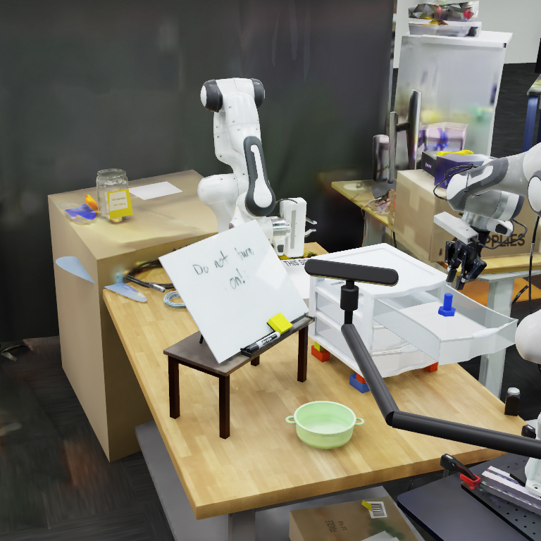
Looking through the camera, the green bowl at x=320, y=417 is about 2.2 m away.
Relative to the camera, the yellow eraser at x=275, y=322 sits at a depth of 2.2 m.
From the lens, the dark brown small stand at x=184, y=354 is about 2.2 m away.
Seen from the camera, of point x=133, y=301 and the white board at x=221, y=304 the further one is point x=133, y=301.
The distance between the lens and the small black bottle at x=513, y=399 is 2.3 m.
In the depth comparison of point x=217, y=449 and point x=124, y=284, the closer one is point x=217, y=449.
The distance between the lens and point x=462, y=205 is 2.1 m.
